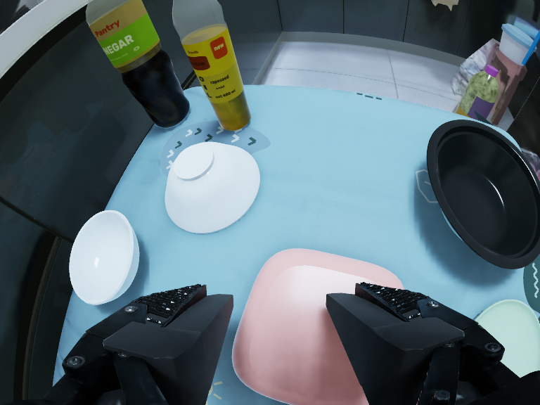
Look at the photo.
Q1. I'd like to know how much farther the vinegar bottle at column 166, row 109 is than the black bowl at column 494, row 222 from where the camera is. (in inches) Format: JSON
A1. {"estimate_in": 4.3}

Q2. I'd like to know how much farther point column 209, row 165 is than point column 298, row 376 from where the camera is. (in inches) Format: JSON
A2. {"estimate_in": 2.9}

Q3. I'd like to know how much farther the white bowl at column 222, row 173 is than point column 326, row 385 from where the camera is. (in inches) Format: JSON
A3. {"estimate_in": 3.4}

